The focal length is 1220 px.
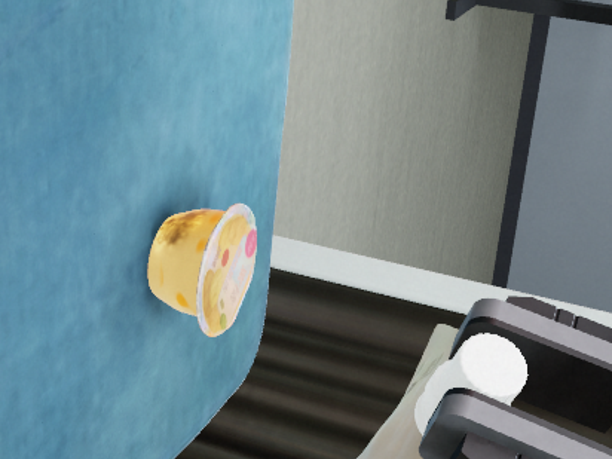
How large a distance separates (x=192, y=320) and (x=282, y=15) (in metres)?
0.241

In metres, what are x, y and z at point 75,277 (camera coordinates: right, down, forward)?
(-0.135, 0.028, 0.709)

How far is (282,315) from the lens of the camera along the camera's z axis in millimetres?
1571

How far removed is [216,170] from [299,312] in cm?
72.0

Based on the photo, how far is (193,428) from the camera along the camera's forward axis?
936 millimetres

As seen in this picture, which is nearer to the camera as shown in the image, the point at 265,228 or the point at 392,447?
the point at 392,447

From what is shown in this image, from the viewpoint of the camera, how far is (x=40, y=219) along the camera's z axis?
25.96 inches

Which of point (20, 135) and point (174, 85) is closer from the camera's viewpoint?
point (20, 135)

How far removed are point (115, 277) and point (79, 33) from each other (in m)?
0.168

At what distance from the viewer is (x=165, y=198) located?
802mm

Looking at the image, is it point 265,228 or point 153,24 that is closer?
point 153,24

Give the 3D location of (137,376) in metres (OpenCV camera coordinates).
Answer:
(-0.114, 0.100, 0.819)

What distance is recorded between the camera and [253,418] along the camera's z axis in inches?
58.26

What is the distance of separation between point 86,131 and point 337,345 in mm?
886

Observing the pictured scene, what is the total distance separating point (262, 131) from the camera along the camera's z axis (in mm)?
938

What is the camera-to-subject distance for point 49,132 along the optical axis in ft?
2.132

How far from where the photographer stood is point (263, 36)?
901mm
